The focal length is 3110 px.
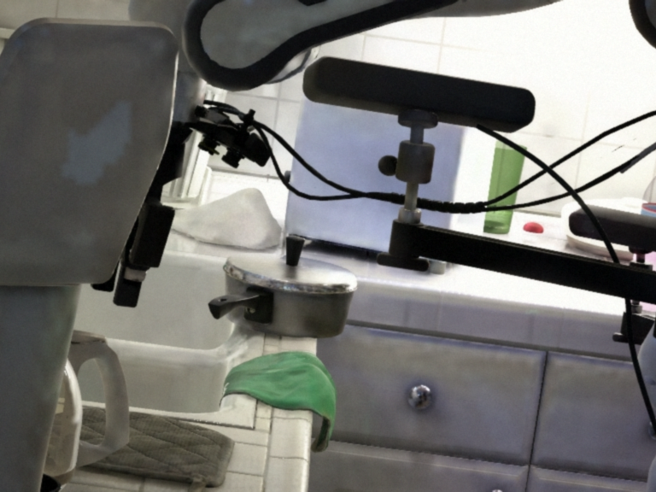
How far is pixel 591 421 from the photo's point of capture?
156.49 inches

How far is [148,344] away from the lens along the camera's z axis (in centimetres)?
354.3

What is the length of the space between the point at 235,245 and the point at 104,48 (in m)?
1.863

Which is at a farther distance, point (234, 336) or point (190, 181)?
point (190, 181)

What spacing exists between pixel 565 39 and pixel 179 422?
1.583 m

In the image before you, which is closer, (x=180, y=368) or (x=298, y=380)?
(x=298, y=380)

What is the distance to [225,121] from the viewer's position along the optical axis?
2.891 m

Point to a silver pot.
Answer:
[289,317]

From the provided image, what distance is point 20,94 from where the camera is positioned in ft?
7.093

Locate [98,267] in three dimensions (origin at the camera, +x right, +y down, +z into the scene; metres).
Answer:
(-0.169, 0.016, 2.291)

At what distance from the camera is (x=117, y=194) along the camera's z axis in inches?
88.63

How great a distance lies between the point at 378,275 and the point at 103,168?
5.803ft

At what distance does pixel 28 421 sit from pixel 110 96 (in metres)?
0.291

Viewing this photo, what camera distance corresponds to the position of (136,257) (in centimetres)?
282.7

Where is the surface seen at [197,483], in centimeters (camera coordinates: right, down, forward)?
(-12.1, 22.0, 288.5)

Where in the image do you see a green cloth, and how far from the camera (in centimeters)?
(297, 371), 330.7 centimeters

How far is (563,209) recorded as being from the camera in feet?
14.380

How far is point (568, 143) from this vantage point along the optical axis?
14.868 ft

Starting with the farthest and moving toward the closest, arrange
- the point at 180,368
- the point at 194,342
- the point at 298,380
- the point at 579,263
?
the point at 194,342 → the point at 180,368 → the point at 298,380 → the point at 579,263

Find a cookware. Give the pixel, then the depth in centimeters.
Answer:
(270, 265), 359.2 centimeters
